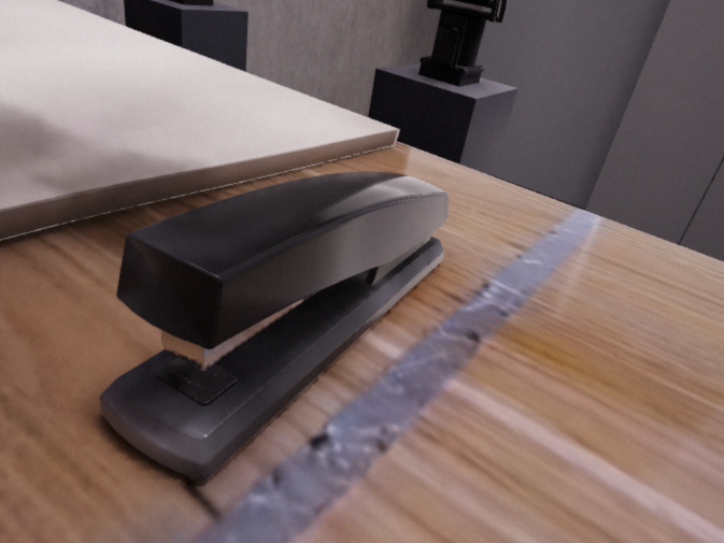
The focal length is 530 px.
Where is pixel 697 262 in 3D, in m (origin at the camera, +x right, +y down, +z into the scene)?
(0.194, -0.005, 0.303)

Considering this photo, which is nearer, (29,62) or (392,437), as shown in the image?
(392,437)

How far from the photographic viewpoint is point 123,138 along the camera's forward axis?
0.941 ft

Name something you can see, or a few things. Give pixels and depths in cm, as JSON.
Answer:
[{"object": "black stapler", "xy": [301, 304], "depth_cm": 18.5}, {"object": "white slab", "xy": [118, 130], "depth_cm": 29.5}]

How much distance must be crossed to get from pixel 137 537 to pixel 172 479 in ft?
0.05

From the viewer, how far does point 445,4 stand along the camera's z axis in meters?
0.64

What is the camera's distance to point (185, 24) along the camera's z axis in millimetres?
837

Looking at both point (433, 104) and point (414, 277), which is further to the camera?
point (433, 104)

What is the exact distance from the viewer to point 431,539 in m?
0.13

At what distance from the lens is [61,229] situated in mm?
228

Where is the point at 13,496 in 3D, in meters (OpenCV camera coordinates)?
(-0.081, 0.052, 0.125)

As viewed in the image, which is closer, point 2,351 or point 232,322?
point 232,322

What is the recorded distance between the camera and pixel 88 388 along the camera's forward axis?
0.16 m

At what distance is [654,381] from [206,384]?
6.45 inches

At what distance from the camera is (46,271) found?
201mm

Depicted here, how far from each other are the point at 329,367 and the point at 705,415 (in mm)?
135

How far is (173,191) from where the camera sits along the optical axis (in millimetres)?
262

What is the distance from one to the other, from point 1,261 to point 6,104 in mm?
149
